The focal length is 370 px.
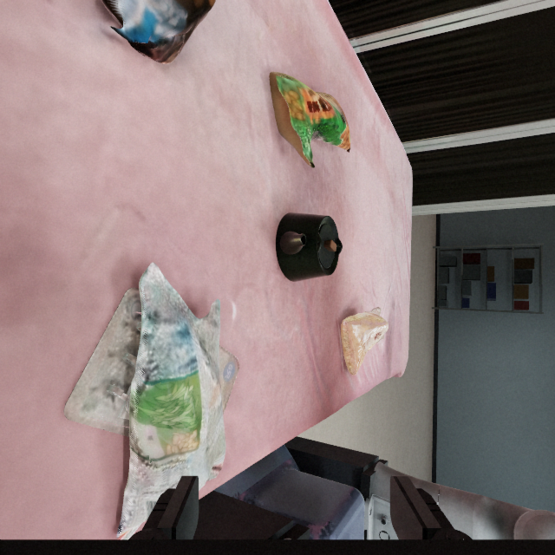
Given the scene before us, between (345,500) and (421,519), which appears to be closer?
(421,519)

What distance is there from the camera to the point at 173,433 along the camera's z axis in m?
0.28

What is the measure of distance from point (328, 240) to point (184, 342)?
0.873 ft

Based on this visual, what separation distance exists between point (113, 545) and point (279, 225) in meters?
0.47

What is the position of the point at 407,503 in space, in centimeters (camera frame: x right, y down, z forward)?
(5.0, 8.7, 14.5)

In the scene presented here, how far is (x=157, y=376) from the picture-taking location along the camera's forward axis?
26.7cm

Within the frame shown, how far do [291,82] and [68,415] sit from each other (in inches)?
17.00

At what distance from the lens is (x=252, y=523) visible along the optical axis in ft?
1.71

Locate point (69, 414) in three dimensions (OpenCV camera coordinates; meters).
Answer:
(-0.138, 0.092, 0.250)

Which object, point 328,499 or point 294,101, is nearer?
point 294,101

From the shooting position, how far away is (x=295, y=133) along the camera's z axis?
0.48 metres

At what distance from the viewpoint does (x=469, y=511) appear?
2.502ft

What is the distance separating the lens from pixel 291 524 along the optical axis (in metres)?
0.54

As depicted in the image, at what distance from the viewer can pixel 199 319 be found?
0.33m

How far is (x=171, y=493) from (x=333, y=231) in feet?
1.38

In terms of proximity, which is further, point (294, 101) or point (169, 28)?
point (294, 101)

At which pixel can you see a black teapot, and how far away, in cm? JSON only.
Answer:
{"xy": [290, 245], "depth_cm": 46.5}

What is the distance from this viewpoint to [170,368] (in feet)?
0.89
